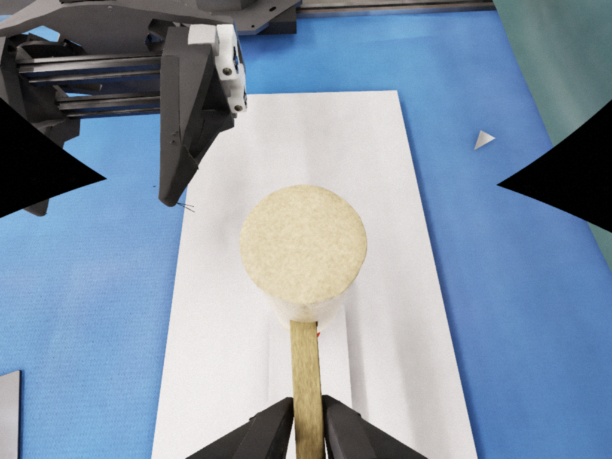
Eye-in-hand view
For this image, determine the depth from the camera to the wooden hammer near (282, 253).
10.3cm
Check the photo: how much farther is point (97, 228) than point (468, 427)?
7.9cm
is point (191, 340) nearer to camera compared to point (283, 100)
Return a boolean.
true
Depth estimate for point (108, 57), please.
17.6cm
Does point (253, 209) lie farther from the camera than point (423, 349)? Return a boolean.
false
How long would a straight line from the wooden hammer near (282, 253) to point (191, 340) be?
18.2cm
